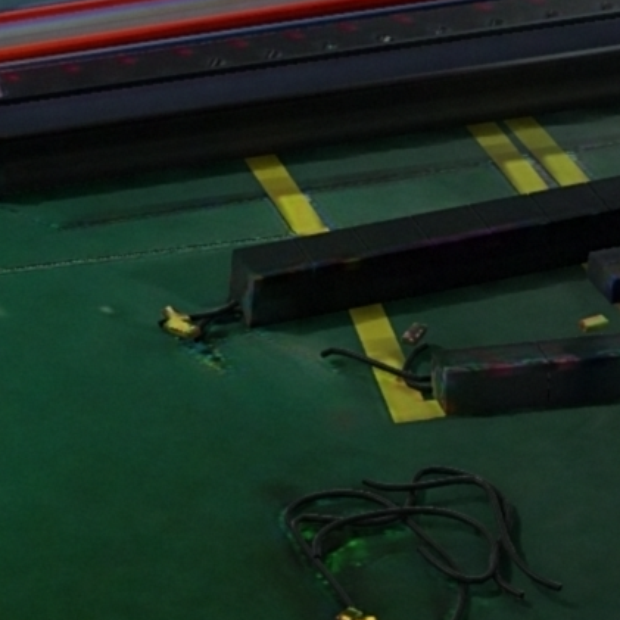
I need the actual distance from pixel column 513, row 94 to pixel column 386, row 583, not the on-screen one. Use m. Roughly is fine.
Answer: 0.6 meters
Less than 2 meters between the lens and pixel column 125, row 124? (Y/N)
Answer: N
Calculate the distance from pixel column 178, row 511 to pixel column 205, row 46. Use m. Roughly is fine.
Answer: 0.6 meters
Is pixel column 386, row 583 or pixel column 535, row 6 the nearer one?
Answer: pixel column 386, row 583
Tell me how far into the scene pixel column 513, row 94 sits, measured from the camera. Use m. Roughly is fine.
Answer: 4.2 meters
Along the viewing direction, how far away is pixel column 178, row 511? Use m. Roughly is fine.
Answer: 3.8 meters
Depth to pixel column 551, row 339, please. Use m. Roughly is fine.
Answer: 3.9 meters
